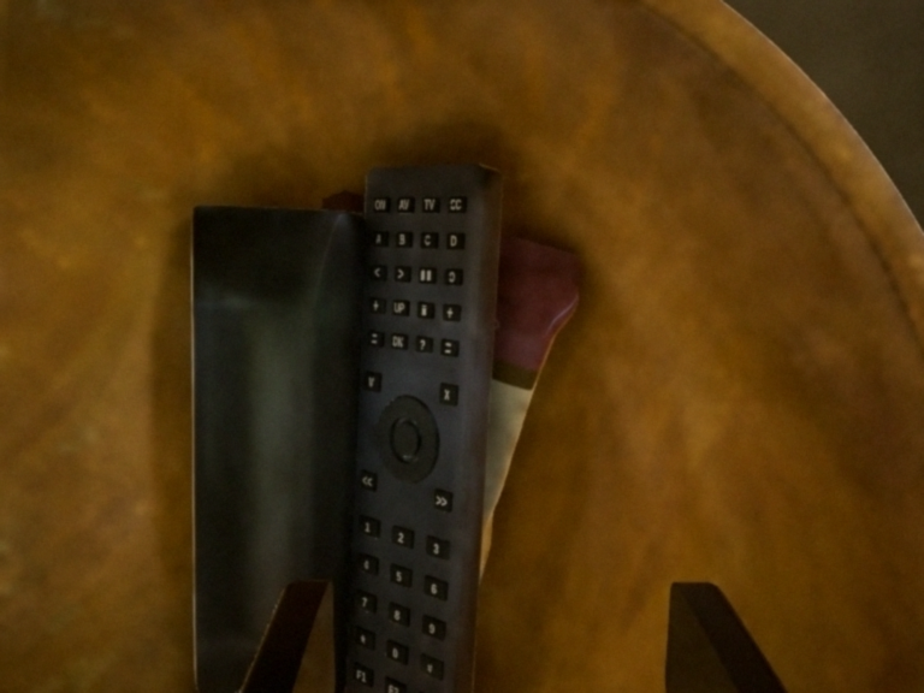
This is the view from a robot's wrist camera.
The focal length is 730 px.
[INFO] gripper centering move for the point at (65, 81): 106 mm left, then 99 mm up
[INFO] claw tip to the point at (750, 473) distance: 110 mm
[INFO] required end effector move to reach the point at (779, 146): 52 mm right, then 80 mm up, then 26 mm forward
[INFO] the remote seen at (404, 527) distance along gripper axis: 92 mm
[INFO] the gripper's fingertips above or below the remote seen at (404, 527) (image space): below
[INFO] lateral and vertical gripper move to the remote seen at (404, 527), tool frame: 24 mm left, then 28 mm down
